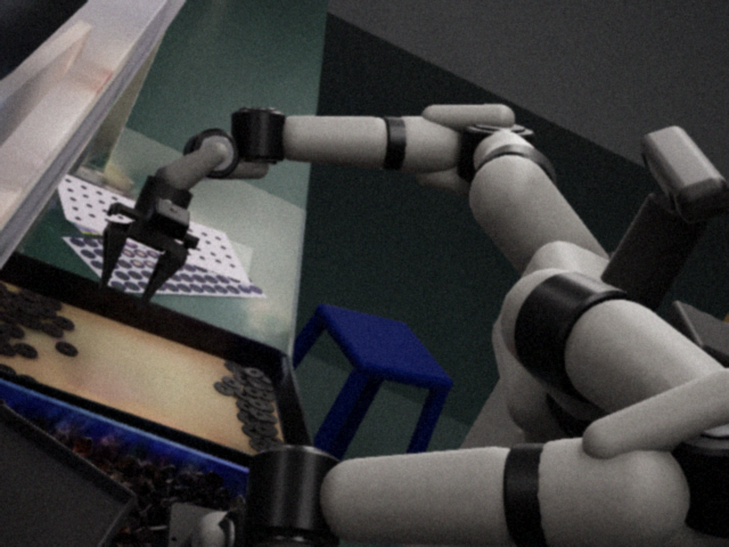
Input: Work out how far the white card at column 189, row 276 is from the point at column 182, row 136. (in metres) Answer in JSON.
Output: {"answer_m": 0.66}
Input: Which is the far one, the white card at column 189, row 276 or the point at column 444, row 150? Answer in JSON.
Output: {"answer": "white card at column 189, row 276"}
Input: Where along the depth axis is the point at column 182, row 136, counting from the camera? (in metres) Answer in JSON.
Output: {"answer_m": 2.67}
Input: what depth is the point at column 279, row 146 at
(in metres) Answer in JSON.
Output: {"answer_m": 1.59}
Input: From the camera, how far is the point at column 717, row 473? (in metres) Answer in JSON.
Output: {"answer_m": 0.80}
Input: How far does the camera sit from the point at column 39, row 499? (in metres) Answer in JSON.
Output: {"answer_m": 1.11}
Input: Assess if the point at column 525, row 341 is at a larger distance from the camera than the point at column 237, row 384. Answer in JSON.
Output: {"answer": false}
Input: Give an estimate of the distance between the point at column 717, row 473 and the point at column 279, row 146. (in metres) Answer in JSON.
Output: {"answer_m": 0.89}
